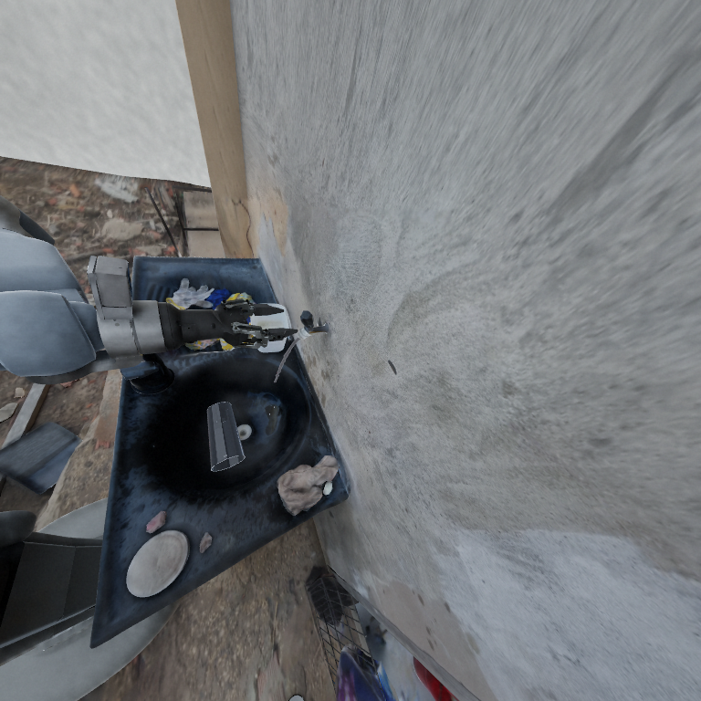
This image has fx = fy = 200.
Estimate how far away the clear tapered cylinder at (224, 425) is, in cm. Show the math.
Physical size ~ 22.2 cm
Endpoints: (222, 401), (228, 468)
Apparent size = sqrt((228 - 222)**2 + (468 - 401)**2) = 67 px
Distance = focal length * physical size / apparent size = 200 * 22.2 / 67 = 66.3 cm
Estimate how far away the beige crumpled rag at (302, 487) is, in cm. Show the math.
Physical size ~ 14.9 cm
Endpoints: (280, 496), (334, 475)
Apparent size = sqrt((334 - 280)**2 + (496 - 475)**2) = 58 px
Distance = focal length * physical size / apparent size = 200 * 14.9 / 58 = 51.4 cm
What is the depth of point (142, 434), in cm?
55.0
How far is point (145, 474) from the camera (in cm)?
49.9
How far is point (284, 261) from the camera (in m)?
0.708
